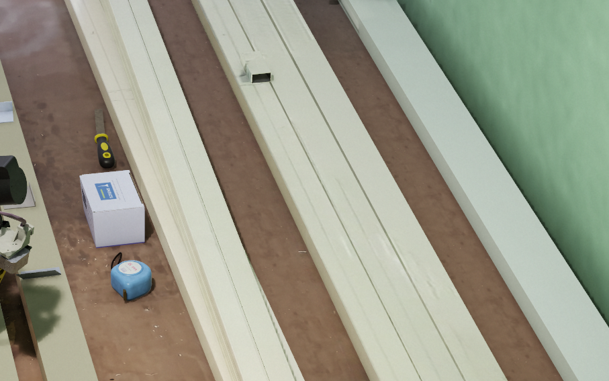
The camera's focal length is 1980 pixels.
A straight line from the bracket @ (x=35, y=273) to the blue tape measure @ (x=133, y=273) would be 0.16 metres long.
The distance between the camera and the bracket @ (x=35, y=273) comes out to 3.27 metres.
distance from the white closed box @ (x=116, y=206) to the long profile @ (x=563, y=326) is roughly 0.80 metres
The point at (x=119, y=46) and the point at (x=245, y=361) sit about 1.13 metres from each other.
The white closed box @ (x=116, y=206) has a depth from the camera of 3.41 metres.
